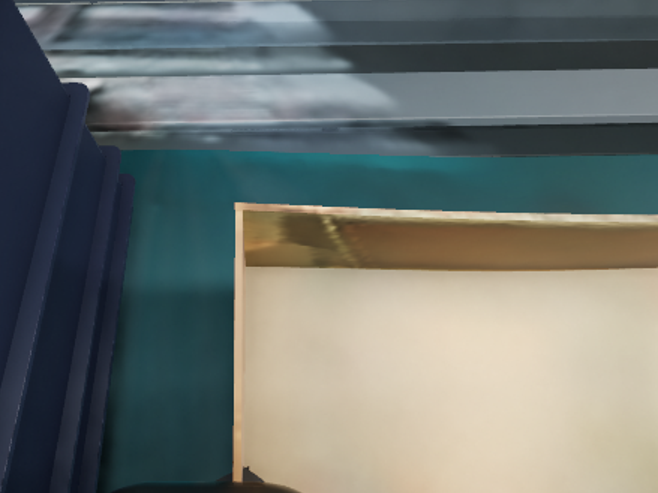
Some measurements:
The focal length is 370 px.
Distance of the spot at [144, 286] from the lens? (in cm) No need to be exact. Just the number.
35
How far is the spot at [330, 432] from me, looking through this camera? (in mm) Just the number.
209
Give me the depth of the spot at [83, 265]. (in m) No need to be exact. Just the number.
0.25
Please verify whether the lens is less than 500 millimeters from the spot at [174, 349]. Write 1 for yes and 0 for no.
1
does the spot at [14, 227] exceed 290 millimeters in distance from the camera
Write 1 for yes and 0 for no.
0
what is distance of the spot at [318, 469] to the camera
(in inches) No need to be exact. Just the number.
8
